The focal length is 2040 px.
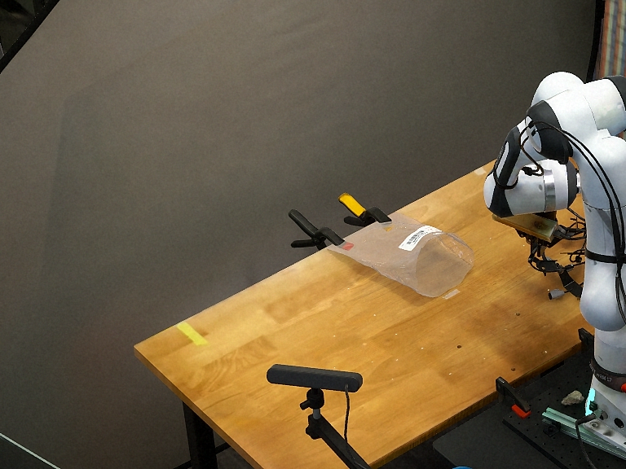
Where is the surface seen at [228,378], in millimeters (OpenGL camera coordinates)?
(-175, -299, -4246)

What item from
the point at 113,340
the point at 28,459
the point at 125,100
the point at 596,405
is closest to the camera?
the point at 28,459

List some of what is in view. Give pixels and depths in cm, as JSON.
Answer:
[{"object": "clamp", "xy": [373, 215], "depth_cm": 460.9}, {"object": "clear plastic bag", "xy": [421, 265], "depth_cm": 449.1}]

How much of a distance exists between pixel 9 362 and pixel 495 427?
3.840 ft

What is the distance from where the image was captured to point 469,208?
182.71 inches

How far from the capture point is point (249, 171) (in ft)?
15.50

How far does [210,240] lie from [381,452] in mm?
909

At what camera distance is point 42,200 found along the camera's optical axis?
443.1 centimetres

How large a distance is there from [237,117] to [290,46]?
0.660 feet

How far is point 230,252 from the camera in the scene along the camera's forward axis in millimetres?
4813

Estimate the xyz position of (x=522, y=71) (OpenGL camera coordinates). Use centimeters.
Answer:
(52.1, 40.5, -507.2)

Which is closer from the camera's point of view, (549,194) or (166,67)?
(549,194)

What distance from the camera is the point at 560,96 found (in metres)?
3.69

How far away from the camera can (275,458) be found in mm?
4053

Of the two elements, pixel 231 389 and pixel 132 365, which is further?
pixel 132 365

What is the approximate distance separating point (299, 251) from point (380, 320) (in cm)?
62.4

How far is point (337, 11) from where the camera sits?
4.64 m

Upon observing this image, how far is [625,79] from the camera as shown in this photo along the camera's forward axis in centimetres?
370.4
